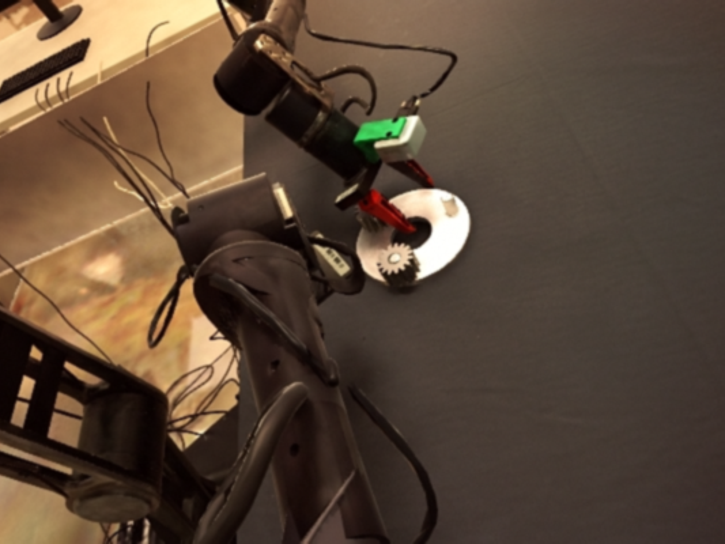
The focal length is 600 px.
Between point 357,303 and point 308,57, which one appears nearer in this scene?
point 357,303

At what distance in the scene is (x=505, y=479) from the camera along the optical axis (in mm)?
499

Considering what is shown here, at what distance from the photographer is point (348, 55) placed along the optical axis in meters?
1.004

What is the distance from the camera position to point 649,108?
2.216 ft

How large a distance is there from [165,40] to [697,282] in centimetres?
163.7

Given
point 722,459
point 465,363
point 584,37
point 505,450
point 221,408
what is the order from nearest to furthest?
point 722,459, point 505,450, point 465,363, point 584,37, point 221,408

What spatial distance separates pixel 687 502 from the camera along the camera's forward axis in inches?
17.28

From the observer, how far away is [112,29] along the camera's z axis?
1974 millimetres

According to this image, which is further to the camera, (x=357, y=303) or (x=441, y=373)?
(x=357, y=303)

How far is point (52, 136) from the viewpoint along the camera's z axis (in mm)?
1667

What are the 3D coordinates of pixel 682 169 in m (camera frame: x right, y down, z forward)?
(0.322, -0.103, 0.610)

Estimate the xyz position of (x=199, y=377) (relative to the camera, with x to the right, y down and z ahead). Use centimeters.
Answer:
(-52.8, 34.1, 195.3)

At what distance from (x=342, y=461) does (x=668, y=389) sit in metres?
0.352

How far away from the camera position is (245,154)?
3.116 ft

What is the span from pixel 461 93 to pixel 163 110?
3.615 ft

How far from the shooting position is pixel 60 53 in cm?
197.3

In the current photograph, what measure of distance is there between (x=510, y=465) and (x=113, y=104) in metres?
1.504
